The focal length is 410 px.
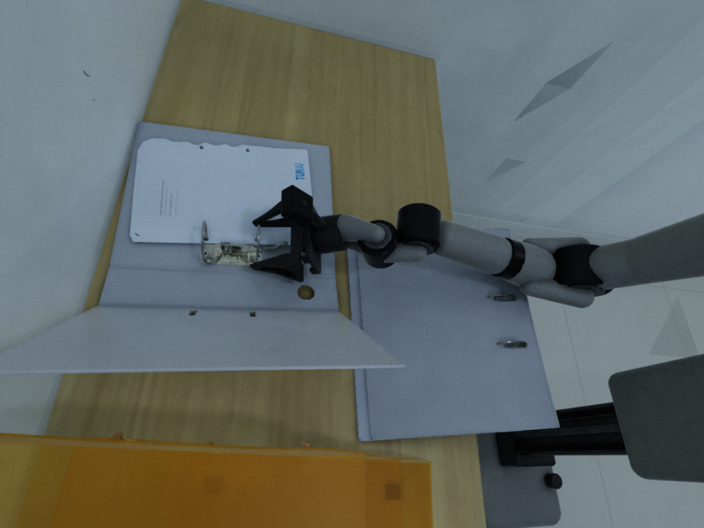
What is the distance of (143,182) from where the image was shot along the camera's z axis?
672 mm

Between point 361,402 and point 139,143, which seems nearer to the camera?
point 361,402

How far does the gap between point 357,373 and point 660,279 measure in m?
0.446

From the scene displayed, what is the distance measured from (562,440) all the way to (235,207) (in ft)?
3.014

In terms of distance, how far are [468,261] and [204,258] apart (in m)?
0.401

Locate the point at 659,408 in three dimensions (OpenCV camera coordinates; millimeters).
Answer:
(475, 224, 629)

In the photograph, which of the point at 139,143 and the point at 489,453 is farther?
the point at 489,453

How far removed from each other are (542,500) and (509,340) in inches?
31.50

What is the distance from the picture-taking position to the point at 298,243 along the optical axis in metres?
0.588

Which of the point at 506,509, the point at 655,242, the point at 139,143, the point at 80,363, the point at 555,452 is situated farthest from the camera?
the point at 506,509

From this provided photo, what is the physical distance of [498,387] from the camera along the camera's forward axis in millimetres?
628

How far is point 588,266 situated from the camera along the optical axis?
61.3cm

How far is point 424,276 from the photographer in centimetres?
70.2

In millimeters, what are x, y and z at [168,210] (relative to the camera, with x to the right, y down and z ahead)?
(-299, -87, 663)

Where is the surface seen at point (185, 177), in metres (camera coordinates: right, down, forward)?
(-0.285, -0.147, 0.696)

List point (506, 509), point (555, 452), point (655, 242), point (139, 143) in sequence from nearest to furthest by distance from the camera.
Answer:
point (655, 242) → point (139, 143) → point (555, 452) → point (506, 509)

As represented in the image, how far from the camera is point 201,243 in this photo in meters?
0.594

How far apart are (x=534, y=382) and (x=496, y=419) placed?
87mm

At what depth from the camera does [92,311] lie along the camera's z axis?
53.0 cm

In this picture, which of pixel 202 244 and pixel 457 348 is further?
pixel 457 348

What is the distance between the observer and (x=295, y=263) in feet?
1.880

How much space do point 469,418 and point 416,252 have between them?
0.870ft

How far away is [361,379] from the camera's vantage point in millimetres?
632
